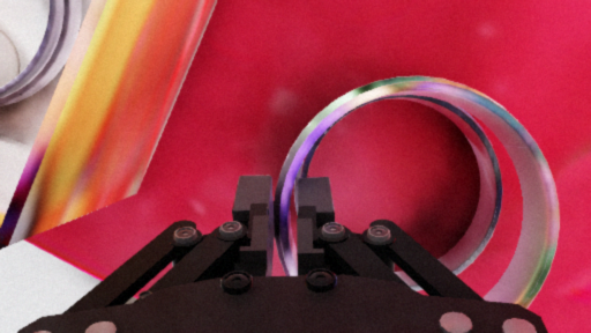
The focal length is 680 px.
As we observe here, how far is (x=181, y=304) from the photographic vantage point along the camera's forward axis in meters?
0.122

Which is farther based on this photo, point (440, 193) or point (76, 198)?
point (440, 193)

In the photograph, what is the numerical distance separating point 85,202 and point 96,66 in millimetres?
53

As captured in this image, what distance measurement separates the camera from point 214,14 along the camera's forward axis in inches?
9.84

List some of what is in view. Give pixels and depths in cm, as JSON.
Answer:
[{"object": "metal ring", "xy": [522, 282], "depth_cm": 17.5}]

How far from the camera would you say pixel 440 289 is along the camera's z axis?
0.130 metres

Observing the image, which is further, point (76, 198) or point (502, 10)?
point (502, 10)

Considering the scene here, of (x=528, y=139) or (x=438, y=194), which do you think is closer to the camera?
(x=528, y=139)

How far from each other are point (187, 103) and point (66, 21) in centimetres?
5.1

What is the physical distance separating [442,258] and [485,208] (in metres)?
0.025

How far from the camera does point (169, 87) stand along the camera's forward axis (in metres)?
0.230

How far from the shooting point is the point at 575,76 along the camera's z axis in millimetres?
251

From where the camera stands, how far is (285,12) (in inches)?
9.84

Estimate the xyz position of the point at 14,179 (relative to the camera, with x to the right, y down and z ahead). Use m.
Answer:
(-0.081, 0.004, 0.196)

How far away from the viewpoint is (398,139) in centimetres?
25.3

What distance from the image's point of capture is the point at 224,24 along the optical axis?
0.250m

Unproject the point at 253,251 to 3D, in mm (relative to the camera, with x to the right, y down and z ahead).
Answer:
(-9, 18, 141)
